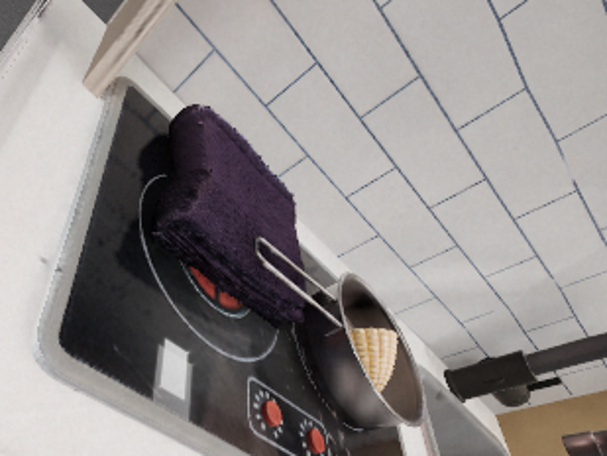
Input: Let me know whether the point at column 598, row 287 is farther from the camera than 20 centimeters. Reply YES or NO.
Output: YES
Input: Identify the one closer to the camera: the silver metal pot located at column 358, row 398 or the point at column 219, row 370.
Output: point at column 219, row 370
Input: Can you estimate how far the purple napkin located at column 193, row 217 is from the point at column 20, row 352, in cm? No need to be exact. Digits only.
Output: 10
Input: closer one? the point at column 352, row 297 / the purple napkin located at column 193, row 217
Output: purple napkin located at column 193, row 217
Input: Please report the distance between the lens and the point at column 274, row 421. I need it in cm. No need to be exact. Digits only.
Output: 21
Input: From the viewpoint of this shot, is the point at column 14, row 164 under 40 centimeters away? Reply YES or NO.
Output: YES
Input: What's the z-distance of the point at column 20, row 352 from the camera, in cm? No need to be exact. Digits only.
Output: 12
